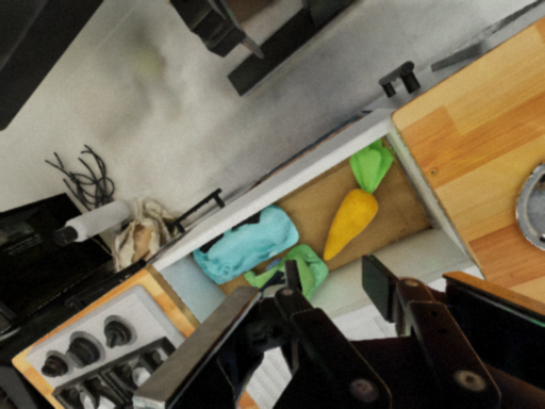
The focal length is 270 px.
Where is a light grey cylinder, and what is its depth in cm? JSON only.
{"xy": [117, 213], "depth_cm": 96.9}
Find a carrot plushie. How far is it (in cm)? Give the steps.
Location: (347, 222)
Endpoints: (345, 197), (377, 207)
Apparent size = √((377 - 345)² + (207 - 197)²) = 34 px
Real size ≈ 3.9 cm
Depth = focal length · real size / apparent size = 270 · 3.9 / 34 = 31.0 cm
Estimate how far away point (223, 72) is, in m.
0.80
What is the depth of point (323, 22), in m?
0.67
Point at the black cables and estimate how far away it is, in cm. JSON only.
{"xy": [97, 184], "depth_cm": 100.6}
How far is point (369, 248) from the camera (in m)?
0.38
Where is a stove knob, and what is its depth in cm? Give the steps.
Location: (54, 367)
Endpoints: (44, 362), (65, 373)
Apparent size = √((65 - 44)² + (373 - 362)²) = 24 px
Real size ≈ 3.4 cm
Depth = focal length · real size / apparent size = 270 · 3.4 / 24 = 38.2 cm
